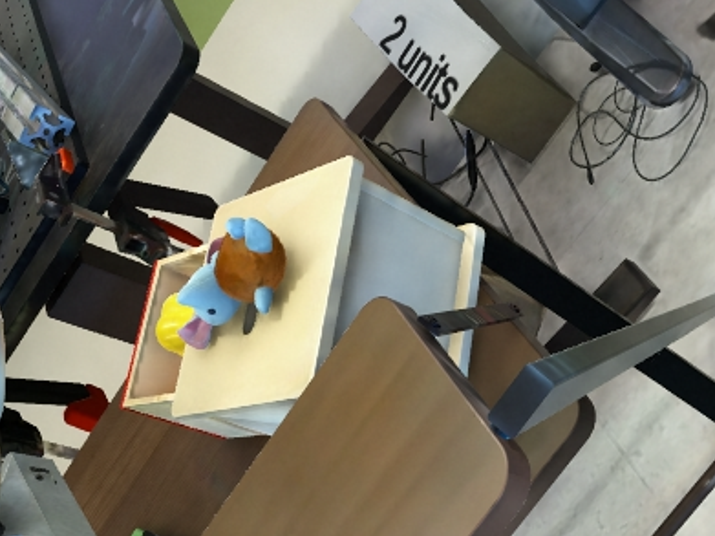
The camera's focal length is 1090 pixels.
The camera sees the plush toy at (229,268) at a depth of 25 in.
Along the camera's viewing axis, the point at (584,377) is 21 in out.
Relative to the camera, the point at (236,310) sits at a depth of 27 in.
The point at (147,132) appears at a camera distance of 40 in.
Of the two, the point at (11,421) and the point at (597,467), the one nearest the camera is the point at (11,421).
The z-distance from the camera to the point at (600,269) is 61 in.
